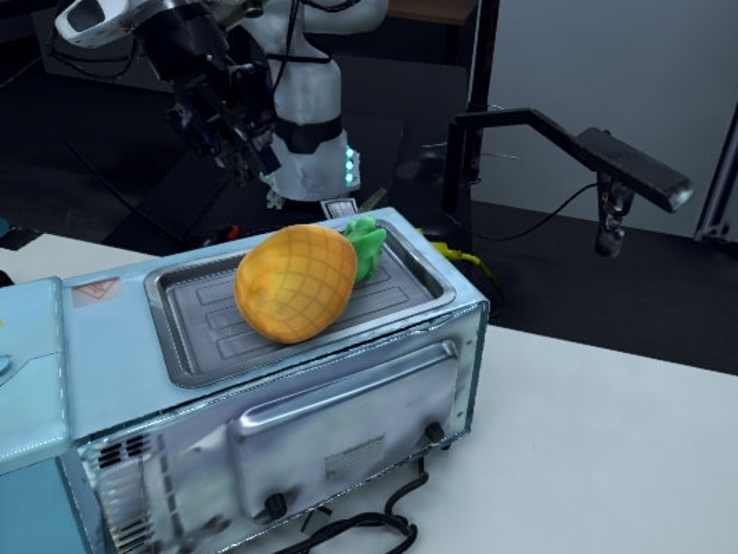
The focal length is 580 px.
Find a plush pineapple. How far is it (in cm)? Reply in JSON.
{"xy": [272, 280], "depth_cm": 39.9}
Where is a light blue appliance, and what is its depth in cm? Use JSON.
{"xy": [382, 395], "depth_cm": 45.7}
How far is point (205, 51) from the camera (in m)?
0.534
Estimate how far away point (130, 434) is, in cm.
36.3
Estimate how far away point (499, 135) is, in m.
2.498
